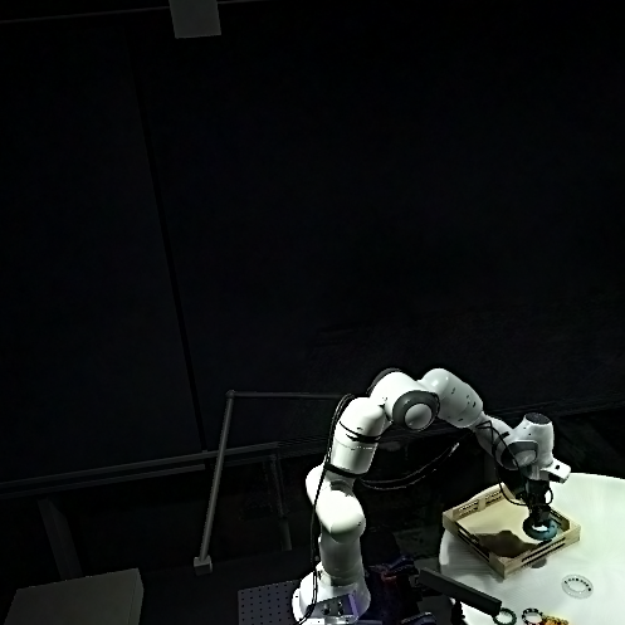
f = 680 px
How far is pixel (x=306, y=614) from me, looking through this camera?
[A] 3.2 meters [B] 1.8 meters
[B]
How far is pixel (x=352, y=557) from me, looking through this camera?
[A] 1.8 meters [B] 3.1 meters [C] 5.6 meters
[A]
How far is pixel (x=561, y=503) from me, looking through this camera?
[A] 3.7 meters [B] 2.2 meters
[B]
